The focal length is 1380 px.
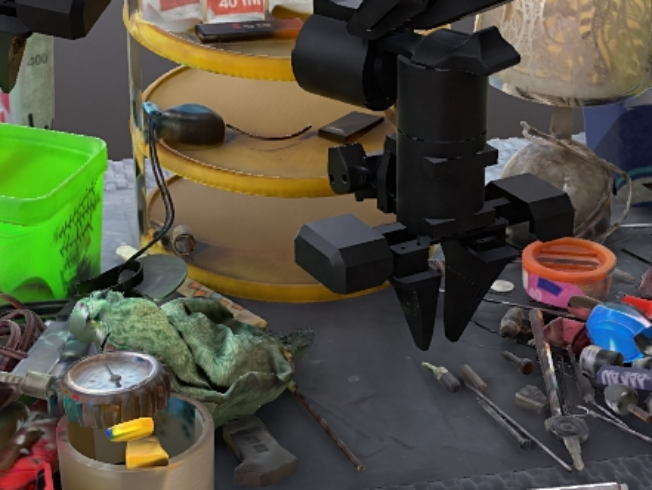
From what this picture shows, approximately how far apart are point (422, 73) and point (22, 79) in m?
0.409

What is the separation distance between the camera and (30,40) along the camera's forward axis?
1.108 meters

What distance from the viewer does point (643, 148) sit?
1169 millimetres

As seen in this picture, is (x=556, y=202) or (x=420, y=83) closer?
(x=420, y=83)

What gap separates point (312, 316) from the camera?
1.028 meters

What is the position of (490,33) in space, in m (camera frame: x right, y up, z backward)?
(0.098, 0.126, -0.827)

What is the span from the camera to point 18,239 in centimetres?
93.9

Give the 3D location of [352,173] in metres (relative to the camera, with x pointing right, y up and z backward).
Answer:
(0.018, 0.046, -0.911)

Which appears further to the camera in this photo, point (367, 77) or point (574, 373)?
point (574, 373)

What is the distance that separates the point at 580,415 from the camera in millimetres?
895

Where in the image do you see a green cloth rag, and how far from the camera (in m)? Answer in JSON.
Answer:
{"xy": [185, 344], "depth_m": 0.839}

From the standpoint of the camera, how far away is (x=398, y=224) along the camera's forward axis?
88.9cm

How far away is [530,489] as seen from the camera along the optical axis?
0.826 m

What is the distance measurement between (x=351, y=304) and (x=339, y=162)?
16.3 centimetres

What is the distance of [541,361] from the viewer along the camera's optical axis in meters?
0.947

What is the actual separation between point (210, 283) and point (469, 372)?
222 mm

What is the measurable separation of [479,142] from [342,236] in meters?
0.103
